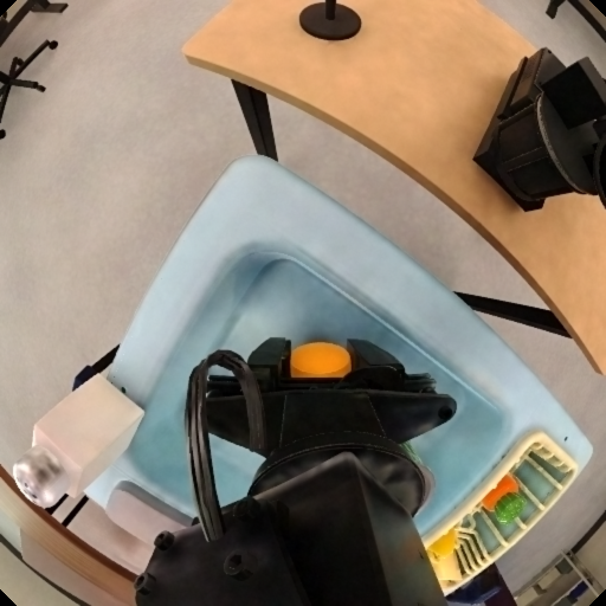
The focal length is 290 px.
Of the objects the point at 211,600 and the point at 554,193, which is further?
the point at 554,193

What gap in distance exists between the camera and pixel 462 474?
156 millimetres

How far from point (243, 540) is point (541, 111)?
276 millimetres

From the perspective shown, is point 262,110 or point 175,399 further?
point 262,110

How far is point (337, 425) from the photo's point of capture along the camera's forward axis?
0.241 feet

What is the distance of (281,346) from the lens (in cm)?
13.6

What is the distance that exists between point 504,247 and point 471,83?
20.5 cm

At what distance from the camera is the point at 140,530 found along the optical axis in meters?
0.134

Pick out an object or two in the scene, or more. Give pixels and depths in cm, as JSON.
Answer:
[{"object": "white container", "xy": [63, 442], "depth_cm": 7.9}, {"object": "yellow dish rack", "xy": [447, 565], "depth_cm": 17.4}]

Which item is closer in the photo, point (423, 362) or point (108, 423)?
point (108, 423)

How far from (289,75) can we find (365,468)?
322 millimetres

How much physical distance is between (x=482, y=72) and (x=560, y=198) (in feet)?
0.621

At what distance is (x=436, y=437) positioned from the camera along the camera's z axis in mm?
195

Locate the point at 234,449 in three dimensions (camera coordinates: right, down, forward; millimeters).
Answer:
(-52, 111, 195)

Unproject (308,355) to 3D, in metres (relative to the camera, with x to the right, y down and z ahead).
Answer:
(0.003, 0.027, 0.145)

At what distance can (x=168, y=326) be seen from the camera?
0.127 metres

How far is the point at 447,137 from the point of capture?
0.240 metres

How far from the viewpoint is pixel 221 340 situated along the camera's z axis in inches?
7.20
